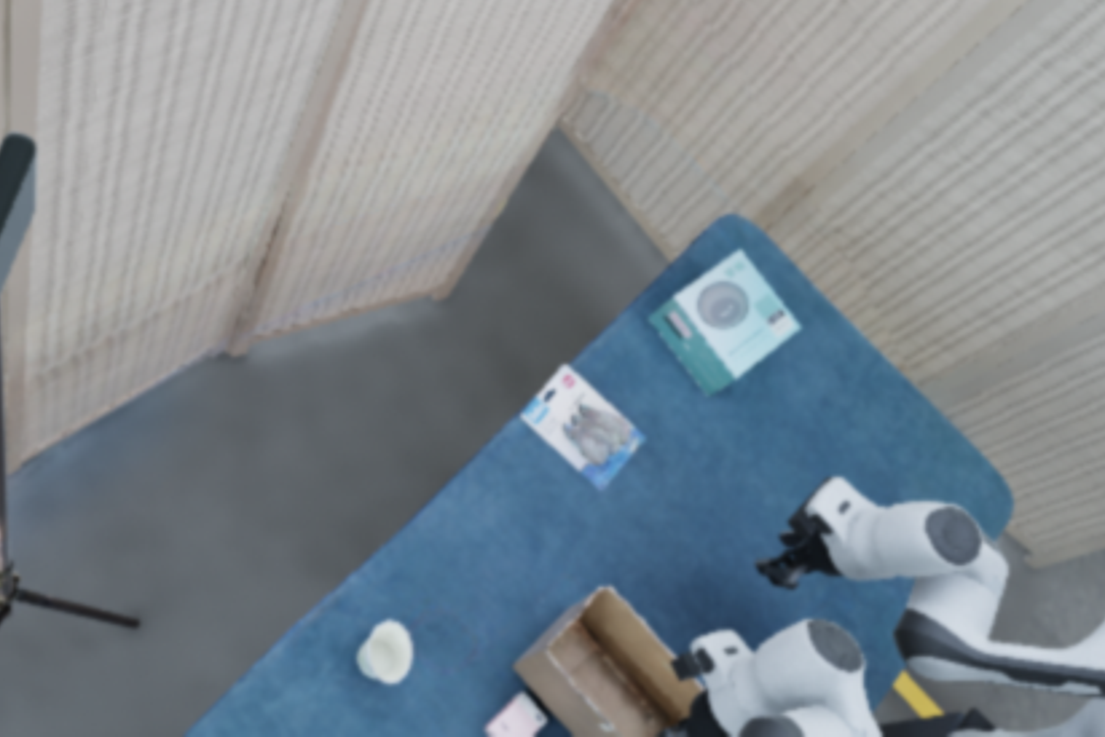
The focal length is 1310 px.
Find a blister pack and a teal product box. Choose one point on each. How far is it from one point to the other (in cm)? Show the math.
Blister pack: pixel (591, 438), depth ≈ 202.1 cm
Teal product box: pixel (722, 312), depth ≈ 208.9 cm
Gap in the image plane ≈ 29.2 cm
Depth gap = 208.9 - 202.1 = 6.8 cm
Total distance = √(gap in the image plane² + depth gap²) = √(29.2² + 6.8²) = 30.0 cm
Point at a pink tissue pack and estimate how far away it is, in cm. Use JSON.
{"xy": [527, 719], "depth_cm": 182.8}
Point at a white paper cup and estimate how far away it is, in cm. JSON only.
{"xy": [398, 652], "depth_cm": 181.5}
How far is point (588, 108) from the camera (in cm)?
300.1
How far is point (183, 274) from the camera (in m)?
2.11
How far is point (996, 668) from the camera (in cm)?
149.9
